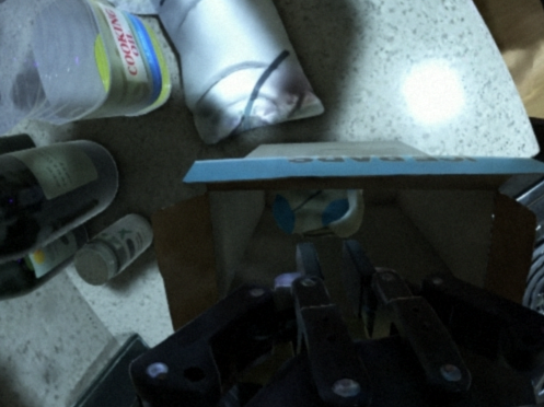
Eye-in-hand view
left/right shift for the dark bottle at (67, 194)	left by 20.7 cm
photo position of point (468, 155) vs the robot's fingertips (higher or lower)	higher
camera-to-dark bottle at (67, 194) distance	29.0 cm
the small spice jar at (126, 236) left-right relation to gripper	left
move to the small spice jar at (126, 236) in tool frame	left by 17.0 cm, down by 5.8 cm and forward by 16.7 cm
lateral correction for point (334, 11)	right by 4.2 cm
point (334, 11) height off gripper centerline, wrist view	up by 16.8 cm
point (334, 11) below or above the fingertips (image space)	above
